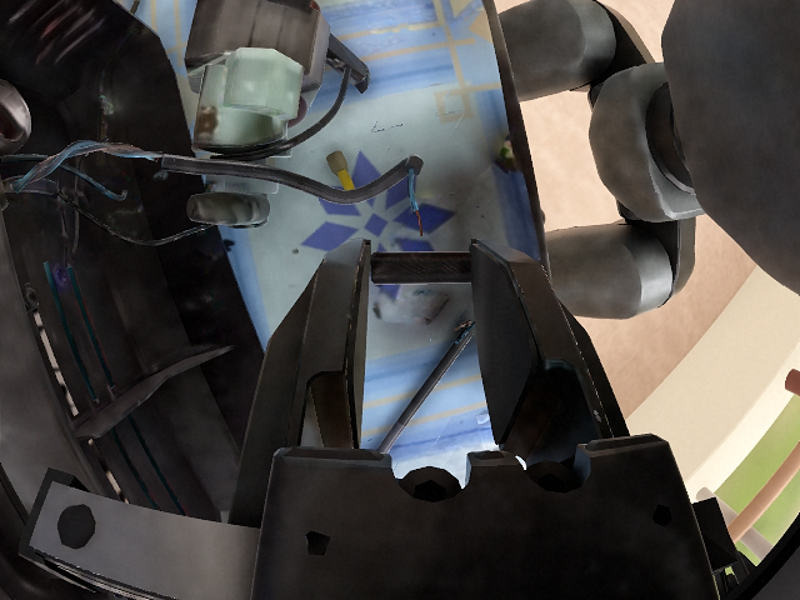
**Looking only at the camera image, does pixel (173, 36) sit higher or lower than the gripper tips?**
Pixel (173, 36) is higher in the camera image.

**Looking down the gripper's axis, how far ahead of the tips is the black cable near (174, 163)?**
1.9 in in the pointing direction.

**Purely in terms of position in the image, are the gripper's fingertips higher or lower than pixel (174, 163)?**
In the image, the gripper's fingertips appear lower than pixel (174, 163).

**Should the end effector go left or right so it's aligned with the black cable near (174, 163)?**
Should be left.

